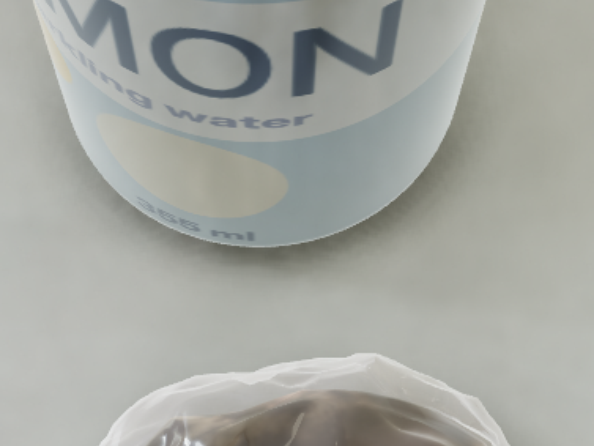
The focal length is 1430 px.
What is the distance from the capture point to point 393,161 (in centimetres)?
21.1

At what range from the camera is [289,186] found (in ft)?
0.667

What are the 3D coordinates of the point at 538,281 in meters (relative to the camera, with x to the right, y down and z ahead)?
(0.039, 0.010, 0.234)

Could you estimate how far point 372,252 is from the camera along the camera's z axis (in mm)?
236

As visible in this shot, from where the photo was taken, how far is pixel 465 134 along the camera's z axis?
0.797 ft

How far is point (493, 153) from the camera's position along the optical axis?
0.794ft

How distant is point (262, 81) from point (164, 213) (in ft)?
0.182

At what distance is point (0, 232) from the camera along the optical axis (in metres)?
0.236

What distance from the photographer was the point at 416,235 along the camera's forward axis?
0.237m

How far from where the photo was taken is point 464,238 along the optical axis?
0.237 metres

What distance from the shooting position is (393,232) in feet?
0.777

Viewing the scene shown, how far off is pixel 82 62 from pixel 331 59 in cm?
3.6

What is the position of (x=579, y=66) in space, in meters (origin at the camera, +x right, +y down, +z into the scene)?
(0.048, -0.027, 0.248)

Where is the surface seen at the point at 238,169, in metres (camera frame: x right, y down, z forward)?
(-0.008, -0.007, 0.197)
